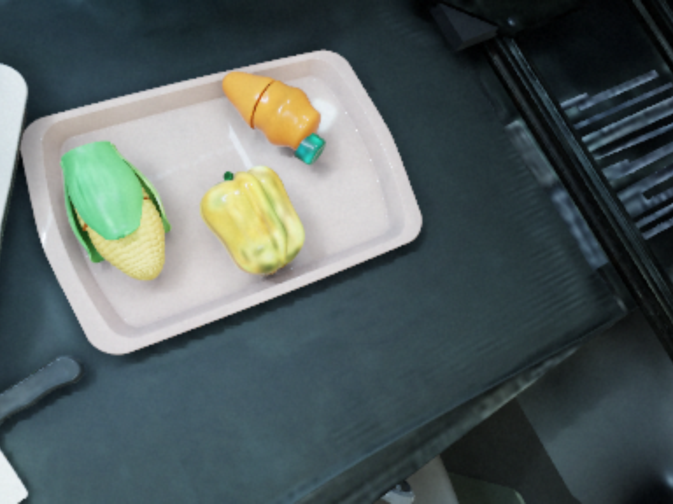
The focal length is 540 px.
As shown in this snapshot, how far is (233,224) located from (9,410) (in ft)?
0.484

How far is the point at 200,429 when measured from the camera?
0.988 feet

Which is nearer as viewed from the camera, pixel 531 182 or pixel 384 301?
pixel 384 301

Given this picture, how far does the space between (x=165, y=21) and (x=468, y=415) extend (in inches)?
13.03

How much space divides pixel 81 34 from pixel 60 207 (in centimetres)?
12.3

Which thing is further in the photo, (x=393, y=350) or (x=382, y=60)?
(x=382, y=60)

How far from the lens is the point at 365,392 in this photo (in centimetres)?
33.2

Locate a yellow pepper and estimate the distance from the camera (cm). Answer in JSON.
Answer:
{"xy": [255, 240], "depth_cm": 29.2}

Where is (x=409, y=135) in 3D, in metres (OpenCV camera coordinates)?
(0.053, -0.084, 0.390)

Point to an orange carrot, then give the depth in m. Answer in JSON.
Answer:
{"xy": [267, 102], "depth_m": 0.327}

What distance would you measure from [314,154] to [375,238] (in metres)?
0.069

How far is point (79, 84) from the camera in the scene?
1.100ft

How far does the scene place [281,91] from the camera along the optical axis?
328mm

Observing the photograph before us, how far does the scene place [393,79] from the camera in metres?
0.399

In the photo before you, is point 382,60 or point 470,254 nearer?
point 470,254

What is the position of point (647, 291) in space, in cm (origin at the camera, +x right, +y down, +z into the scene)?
(22.3, 2.8, 39.1)

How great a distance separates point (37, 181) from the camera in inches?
11.83

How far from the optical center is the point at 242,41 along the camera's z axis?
37.5 cm

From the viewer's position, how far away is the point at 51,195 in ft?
0.991
